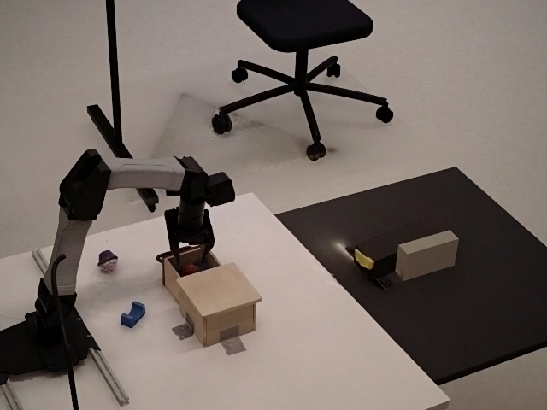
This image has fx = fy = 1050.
Does the blue block seen at <132, 317> sit beyond the 20 feet mark from the camera?
No
What's the as-the-crow-flies distance from the cupcake seen at <108, 259> to the blue block seen at <132, 317>?
About 0.7 feet
Estimate depth: the point at <57, 394>.
About 7.4 feet
Can you estimate how far the point at <316, 382> is from the wooden drawer box seen at <211, 297>?
About 1.0 feet
How far is it from the point at <82, 387> over to the point at <425, 377>?
About 2.5 feet
How much distance lies between the point at <57, 394> and the point at <8, 344>, point to point?
About 0.6 feet
